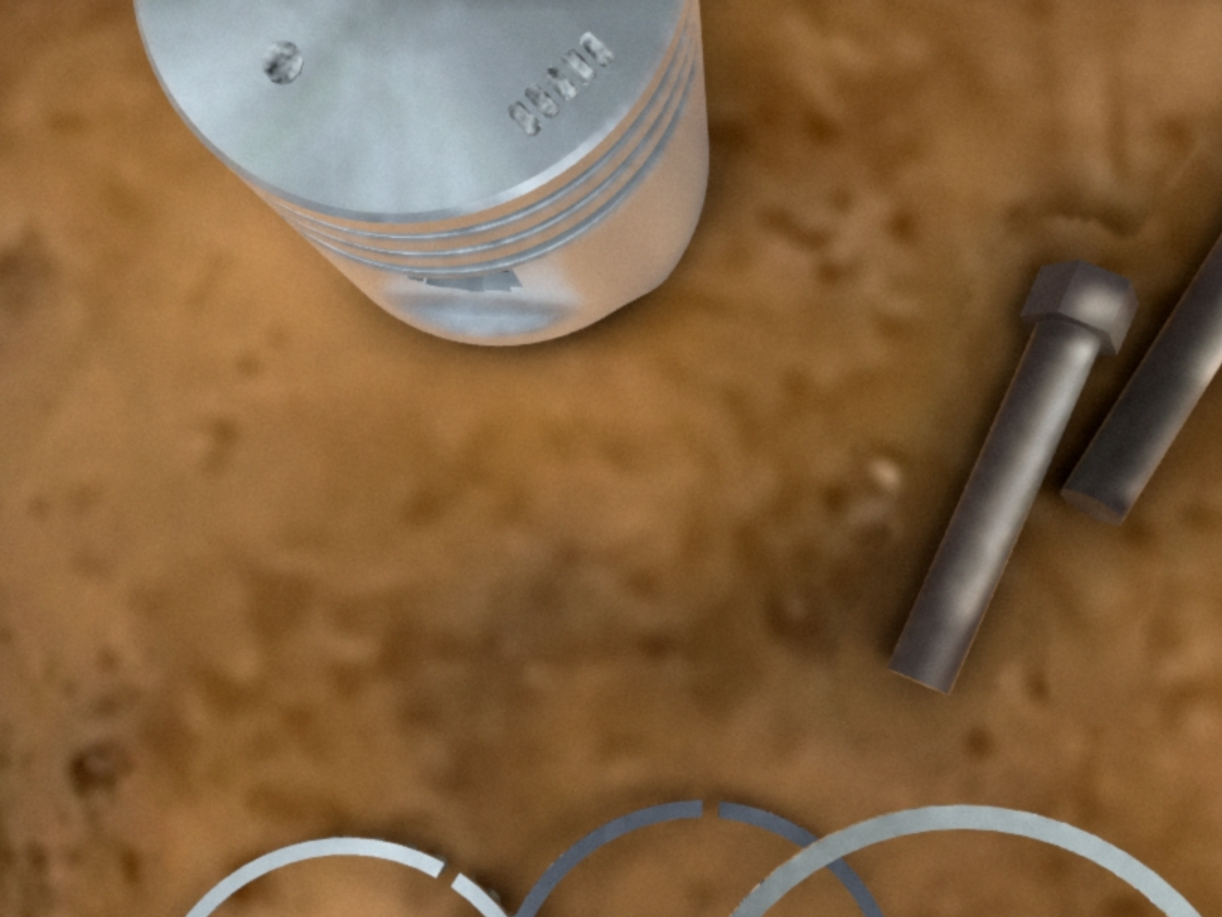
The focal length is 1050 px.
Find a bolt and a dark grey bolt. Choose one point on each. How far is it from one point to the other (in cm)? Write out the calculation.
Bolt: at (1062, 320), depth ≈ 12.8 cm
Dark grey bolt: at (1113, 467), depth ≈ 12.6 cm
Difference in the image plane ≈ 1.9 cm
Depth difference = 12.8 − 12.6 = 0.2 cm
Distance = √(difference in the image plane² + depth difference²) = √(1.9² + 0.2²) = 1.9 cm
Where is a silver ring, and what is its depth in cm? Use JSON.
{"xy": [788, 869], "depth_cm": 9.6}
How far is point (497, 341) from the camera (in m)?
0.135
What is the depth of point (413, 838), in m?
0.139
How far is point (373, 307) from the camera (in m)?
0.144
